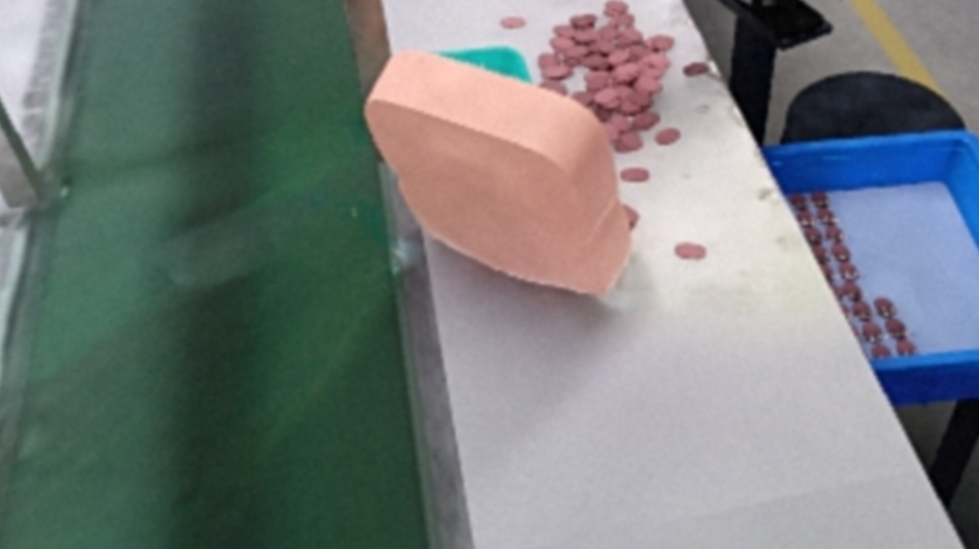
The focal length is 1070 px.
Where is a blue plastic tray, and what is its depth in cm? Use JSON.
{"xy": [843, 163], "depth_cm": 150.9}
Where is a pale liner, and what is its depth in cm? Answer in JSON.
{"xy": [960, 288], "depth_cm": 141.6}
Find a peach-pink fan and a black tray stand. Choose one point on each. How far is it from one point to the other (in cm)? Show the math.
Peach-pink fan: at (513, 157), depth ~ 93.2 cm
Black tray stand: at (954, 439), depth ~ 140.2 cm
Gap across the image ~ 61.7 cm
Depth gap = 140.2 - 93.2 = 47.0 cm
Straight-line distance = sqrt(gap across the image**2 + depth gap**2) = sqrt(61.7**2 + 47.0**2) = 77.6 cm
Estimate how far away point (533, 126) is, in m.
0.925
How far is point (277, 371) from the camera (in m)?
1.041
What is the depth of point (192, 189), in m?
1.222
